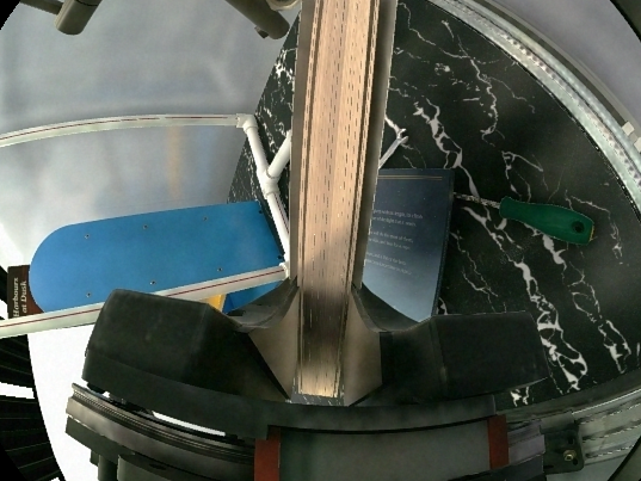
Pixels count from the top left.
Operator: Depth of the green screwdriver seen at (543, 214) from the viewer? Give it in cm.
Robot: Around 15.5 cm.
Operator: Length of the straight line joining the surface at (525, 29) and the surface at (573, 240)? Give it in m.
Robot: 0.254 m
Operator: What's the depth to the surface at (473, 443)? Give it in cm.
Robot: 2.2 cm from the camera.
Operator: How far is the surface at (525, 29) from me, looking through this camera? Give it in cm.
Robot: Close to 17.7 cm.
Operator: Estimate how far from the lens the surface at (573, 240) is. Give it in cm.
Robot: The depth is 13.7 cm.
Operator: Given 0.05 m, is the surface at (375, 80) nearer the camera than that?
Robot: nope
